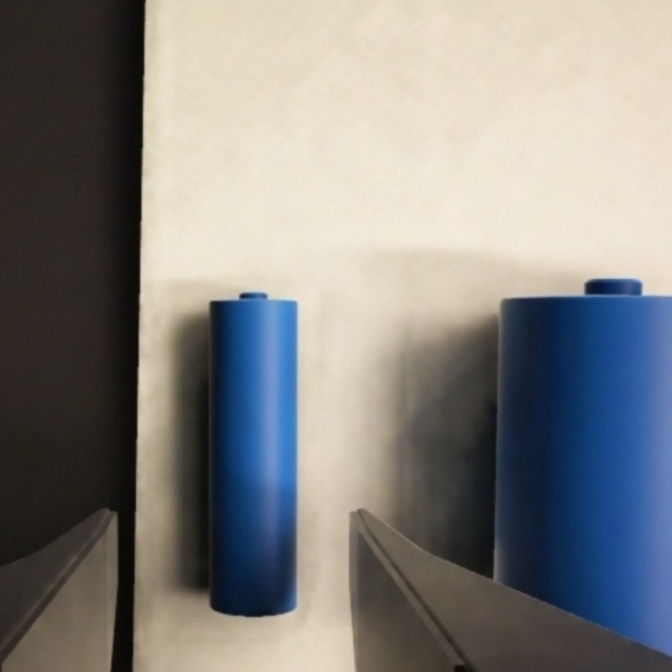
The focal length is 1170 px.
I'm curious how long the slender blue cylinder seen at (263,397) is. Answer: 5.0 centimeters
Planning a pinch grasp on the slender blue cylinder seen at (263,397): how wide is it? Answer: 1.4 centimeters
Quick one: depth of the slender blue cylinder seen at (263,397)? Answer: 18.2 centimeters
